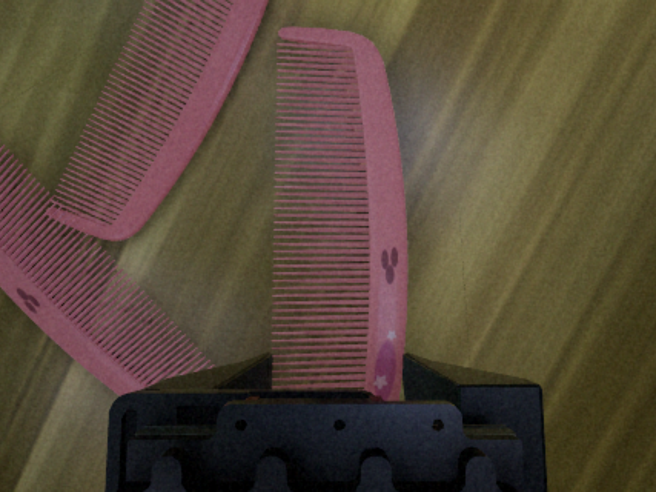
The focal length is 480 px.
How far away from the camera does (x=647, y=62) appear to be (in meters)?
0.236

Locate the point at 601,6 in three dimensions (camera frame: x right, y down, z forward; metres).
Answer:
(0.134, -0.117, 0.234)

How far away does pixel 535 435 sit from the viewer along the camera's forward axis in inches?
4.49

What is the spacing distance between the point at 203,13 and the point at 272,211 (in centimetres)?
10.0

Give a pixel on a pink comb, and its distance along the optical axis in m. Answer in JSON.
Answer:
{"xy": [375, 136], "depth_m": 0.201}

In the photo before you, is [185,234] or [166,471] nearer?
[166,471]

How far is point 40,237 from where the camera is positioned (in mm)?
241

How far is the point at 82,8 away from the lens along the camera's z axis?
236mm

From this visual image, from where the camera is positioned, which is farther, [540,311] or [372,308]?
[540,311]

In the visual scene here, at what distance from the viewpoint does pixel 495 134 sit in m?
0.241

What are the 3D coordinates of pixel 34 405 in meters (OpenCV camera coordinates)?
(-0.154, 0.084, 0.257)

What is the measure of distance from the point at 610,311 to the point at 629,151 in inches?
3.24

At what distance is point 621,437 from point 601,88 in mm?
183

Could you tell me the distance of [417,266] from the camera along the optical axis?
0.813 feet

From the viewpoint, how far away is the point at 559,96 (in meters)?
0.238

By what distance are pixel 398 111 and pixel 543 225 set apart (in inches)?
3.70

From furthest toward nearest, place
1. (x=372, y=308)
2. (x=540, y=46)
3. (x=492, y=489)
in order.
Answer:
(x=540, y=46), (x=372, y=308), (x=492, y=489)

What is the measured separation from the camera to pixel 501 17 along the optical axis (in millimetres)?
235
